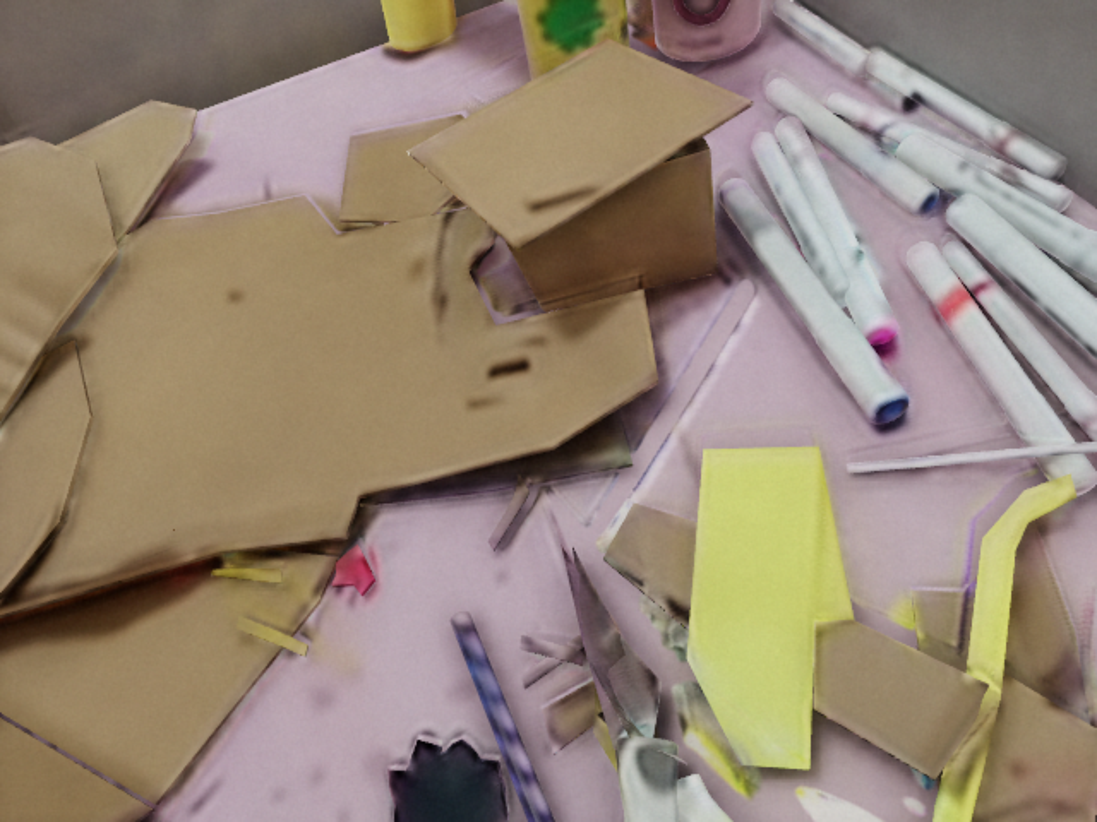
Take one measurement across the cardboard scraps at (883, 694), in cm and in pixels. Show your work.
True span ≈ 3.3 cm
Endpoints: (862, 739), (907, 645)
Span in the image = sqrt((907 - 862)^2 + (739 - 645)^2) = 104 px
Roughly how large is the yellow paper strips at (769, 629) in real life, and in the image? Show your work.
True span ≈ 11.4 cm
Endpoints: (759, 766), (784, 447)
Span in the image = sqrt((784 - 759)^2 + (766 - 447)^2) = 320 px
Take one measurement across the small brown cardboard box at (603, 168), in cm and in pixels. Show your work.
True span ≈ 11.4 cm
Endpoints: (548, 70), (669, 284)
Span in the image = sqrt((669 - 548)^2 + (284 - 70)^2) = 246 px
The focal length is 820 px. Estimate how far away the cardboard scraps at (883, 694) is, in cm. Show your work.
Distance from the camera = focal length * true span / span in the image = 820 * 3.3 / 104 = 26.0 cm
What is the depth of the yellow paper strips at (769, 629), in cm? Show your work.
Distance from the camera = focal length * true span / span in the image = 820 * 11.4 / 320 = 29.2 cm
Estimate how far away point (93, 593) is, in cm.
33.5
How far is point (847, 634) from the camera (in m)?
0.265
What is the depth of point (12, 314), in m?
0.431
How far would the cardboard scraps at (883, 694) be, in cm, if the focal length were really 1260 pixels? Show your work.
Distance from the camera = focal length * true span / span in the image = 1260 * 3.3 / 104 = 40.0 cm
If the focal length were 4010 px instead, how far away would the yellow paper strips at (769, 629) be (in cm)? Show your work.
Distance from the camera = focal length * true span / span in the image = 4010 * 11.4 / 320 = 142.9 cm
